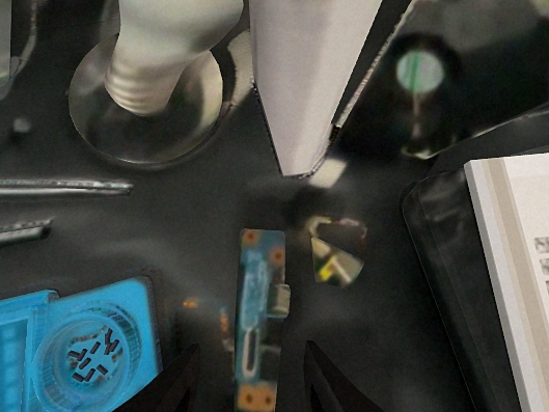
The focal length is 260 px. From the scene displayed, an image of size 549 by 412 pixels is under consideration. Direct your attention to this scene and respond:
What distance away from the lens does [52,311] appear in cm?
11.0

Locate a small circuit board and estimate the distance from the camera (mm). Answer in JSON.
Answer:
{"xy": [257, 285], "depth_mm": 113}

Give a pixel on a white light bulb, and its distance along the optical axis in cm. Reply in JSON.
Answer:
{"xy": [198, 20], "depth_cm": 10.8}

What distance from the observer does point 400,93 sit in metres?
0.132

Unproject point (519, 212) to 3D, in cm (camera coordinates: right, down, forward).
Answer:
(9.6, 0.3, 10.2)

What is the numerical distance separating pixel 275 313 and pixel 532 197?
0.113 m

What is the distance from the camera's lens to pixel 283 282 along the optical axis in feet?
0.372

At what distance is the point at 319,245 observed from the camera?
4.58 inches

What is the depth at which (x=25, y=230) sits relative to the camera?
118 mm

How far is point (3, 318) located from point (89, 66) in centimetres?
12.2

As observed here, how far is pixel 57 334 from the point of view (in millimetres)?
104

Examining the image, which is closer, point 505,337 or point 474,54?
point 505,337

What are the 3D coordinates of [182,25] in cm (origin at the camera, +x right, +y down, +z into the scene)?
(-3.6, -6.9, 10.6)

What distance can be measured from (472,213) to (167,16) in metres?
0.144

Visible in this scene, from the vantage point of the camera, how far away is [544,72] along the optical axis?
0.136 metres

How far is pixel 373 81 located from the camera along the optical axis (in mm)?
134

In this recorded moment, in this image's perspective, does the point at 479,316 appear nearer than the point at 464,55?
Yes

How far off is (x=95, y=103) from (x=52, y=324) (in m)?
0.104
